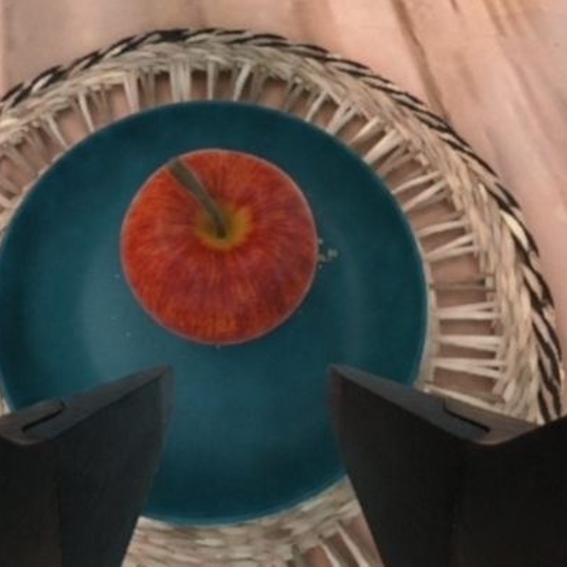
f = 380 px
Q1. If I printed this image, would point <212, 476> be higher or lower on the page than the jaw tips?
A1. In the image, point <212, 476> appears lower than the jaw tips.

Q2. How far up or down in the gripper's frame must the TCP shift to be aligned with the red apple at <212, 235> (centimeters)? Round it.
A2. It's 4 centimeters up.

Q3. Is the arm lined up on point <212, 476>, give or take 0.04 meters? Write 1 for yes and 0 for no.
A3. 0

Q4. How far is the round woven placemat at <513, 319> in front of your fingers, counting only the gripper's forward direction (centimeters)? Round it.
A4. 11 centimeters forward.

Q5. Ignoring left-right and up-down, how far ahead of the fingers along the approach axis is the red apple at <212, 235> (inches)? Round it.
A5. About 2 inches.

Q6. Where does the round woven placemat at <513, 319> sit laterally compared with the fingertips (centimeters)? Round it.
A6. From here, 15 centimeters to the right.

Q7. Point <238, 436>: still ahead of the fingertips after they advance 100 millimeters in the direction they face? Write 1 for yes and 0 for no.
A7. 0

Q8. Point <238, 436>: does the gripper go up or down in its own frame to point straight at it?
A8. Move down.

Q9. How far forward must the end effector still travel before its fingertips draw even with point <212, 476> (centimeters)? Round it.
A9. 6 centimeters.

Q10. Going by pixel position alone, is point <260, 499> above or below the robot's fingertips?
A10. Point <260, 499> appears below the robot's fingertips in the photo.

